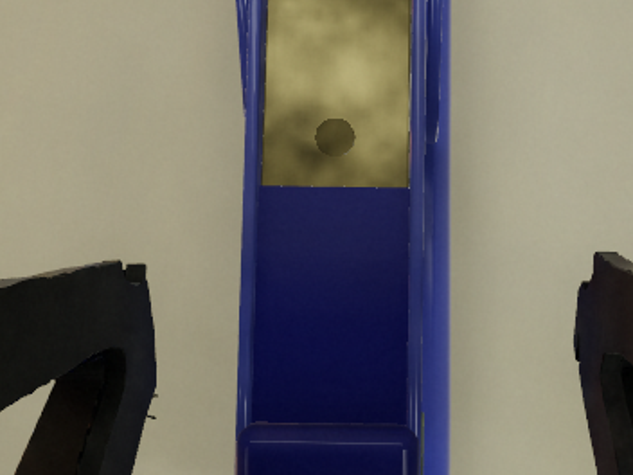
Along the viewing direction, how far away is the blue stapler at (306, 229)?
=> The range from the camera to the blue stapler at (306, 229) is 0.101 m.
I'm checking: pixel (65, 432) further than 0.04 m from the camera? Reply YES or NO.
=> YES
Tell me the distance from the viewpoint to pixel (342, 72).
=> From where the picture was taken, pixel (342, 72) is about 0.101 m away.
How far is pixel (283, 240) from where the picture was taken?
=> Pixel (283, 240) is at a depth of 0.101 m.
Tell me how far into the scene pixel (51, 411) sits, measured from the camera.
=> The range from the camera to pixel (51, 411) is 0.093 m.
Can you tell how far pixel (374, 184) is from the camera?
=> The depth of pixel (374, 184) is 0.101 m.
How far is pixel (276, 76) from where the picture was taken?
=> In camera coordinates, pixel (276, 76) has a depth of 0.102 m.
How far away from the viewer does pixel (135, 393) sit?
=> From the lens, pixel (135, 393) is about 0.100 m away.
